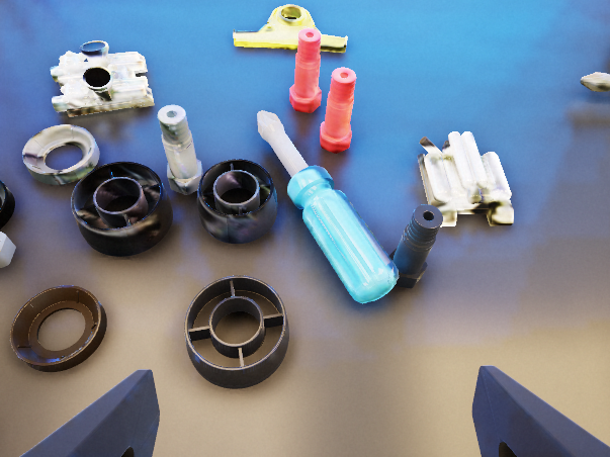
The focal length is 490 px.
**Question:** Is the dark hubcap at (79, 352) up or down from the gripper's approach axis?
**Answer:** For pointing at the dark hubcap at (79, 352), the required vertical shift in the tool frame is down.

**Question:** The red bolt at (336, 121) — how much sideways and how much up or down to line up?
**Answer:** Go 0.014 meters to the right and 0.006 meters up.

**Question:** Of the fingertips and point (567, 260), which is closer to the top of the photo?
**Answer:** Point (567, 260) is nearer the top of the photo than the fingertips.

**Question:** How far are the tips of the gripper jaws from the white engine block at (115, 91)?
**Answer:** Close to 0.262 meters.

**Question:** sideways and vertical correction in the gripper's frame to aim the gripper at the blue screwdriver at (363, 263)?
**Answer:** The sideways and vertical offset from the gripper's axis to the blue screwdriver at (363, 263) is 0.023 meters to the right and 0.042 meters down.

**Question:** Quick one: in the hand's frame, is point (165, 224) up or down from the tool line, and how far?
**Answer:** The TCP, moving up or down in the end effector's frame to center on point (165, 224), needs to go 0.035 meters down.

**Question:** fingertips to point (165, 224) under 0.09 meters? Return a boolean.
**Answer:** False

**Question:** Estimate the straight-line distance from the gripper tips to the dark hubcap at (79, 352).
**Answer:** 0.153 meters, roughly.

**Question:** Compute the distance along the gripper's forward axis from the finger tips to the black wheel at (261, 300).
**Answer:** About 0.115 meters, forward only.

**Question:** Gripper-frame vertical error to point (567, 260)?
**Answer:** The gripper's vertical error to point (567, 260), expressed in its own frame, is 0.061 meters down.

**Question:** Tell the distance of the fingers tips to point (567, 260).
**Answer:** I estimate 0.218 meters.

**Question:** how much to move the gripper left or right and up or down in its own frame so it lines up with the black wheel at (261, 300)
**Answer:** The alignment correction needed for the black wheel at (261, 300) in the end effector's frame is 0.026 meters to the left and 0.058 meters down.

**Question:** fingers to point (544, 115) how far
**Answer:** I estimate 0.302 meters.

